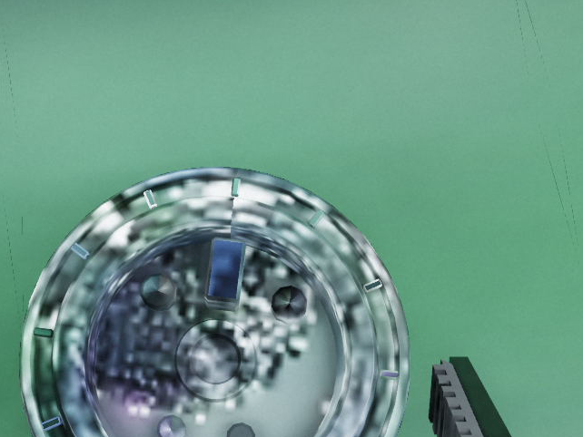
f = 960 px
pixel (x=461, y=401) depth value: 178 millimeters.
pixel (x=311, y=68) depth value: 273 millimeters.
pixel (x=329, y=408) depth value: 172 millimeters.
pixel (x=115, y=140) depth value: 264 millimeters.
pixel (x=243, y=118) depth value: 268 millimeters.
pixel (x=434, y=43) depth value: 277 millimeters.
